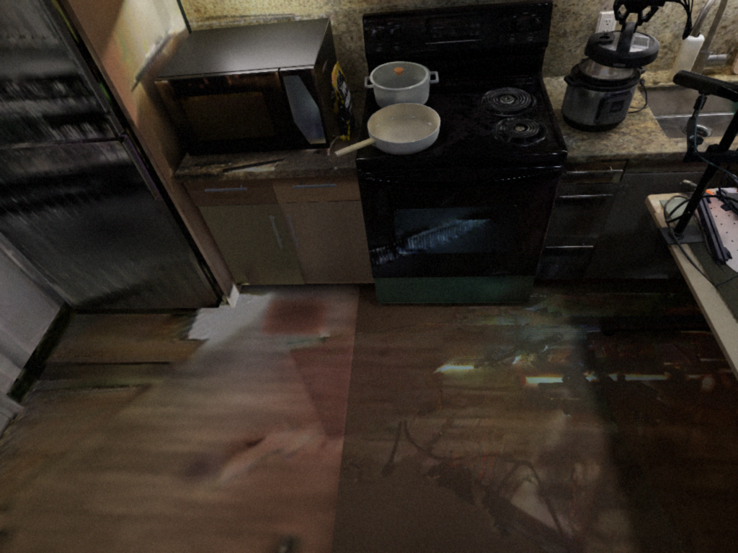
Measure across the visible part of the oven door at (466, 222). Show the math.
Real span ≈ 75.5 cm
Edges: (364, 226), (550, 219)
Apparent span = sqrt((550 - 364)^2 + (226 - 219)^2) = 186 px
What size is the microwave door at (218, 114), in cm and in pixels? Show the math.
Real span ≈ 48.0 cm
Edges: (171, 118), (288, 109)
Apparent span = sqrt((288 - 171)^2 + (118 - 109)^2) = 117 px
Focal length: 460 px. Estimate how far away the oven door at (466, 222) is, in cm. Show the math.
Depth = focal length * real span / apparent span = 460 * 75.5 / 186 = 186.7 cm
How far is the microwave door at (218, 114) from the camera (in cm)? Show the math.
Depth = focal length * real span / apparent span = 460 * 48.0 / 117 = 188.7 cm
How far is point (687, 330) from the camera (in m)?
2.063
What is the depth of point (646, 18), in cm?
152.9
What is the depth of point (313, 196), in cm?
197.9
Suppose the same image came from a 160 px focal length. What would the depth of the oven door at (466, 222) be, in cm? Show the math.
Depth = focal length * real span / apparent span = 160 * 75.5 / 186 = 64.9 cm
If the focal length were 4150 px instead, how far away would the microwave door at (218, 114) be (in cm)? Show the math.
Depth = focal length * real span / apparent span = 4150 * 48.0 / 117 = 1702.6 cm
